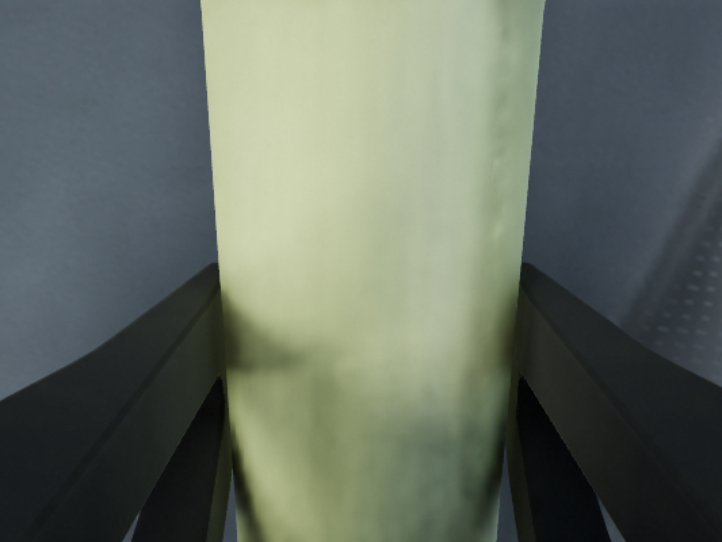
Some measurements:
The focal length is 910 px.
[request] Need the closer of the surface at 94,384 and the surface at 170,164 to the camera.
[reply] the surface at 94,384
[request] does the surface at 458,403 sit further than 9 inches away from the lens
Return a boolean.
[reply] false
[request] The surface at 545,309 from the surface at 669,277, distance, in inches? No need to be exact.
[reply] 3 inches
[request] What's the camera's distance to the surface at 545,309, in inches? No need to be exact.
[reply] 4 inches
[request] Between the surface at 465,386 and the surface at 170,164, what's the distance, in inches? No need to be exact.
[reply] 3 inches
